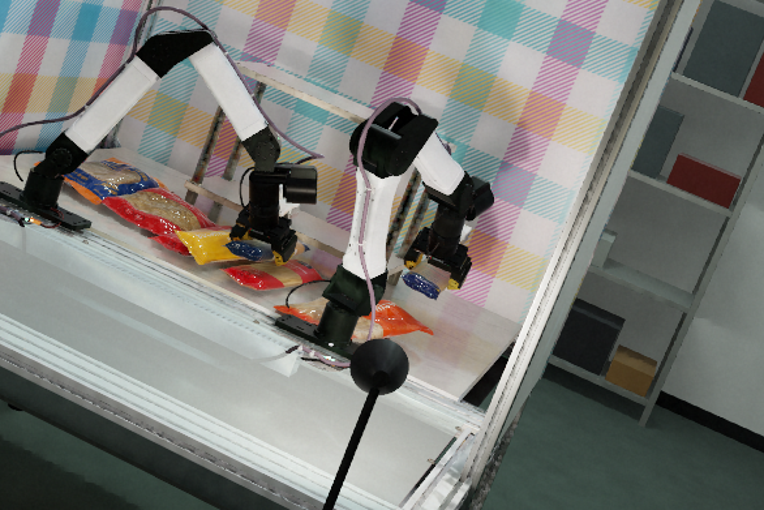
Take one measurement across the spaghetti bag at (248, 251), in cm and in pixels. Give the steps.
True size ~ 8.2 cm
Opposite edges: (229, 251), (272, 251)
Apparent size = 272 - 229 = 43 px
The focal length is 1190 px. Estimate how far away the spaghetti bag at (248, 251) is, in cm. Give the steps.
Distance from the camera = focal length * true size / apparent size = 1190 * 8.2 / 43 = 226.9 cm
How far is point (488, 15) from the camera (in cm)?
275.8
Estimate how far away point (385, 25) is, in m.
2.82
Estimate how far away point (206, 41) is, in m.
2.11
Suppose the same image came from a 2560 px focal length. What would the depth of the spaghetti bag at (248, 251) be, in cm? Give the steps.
Distance from the camera = focal length * true size / apparent size = 2560 * 8.2 / 43 = 488.2 cm
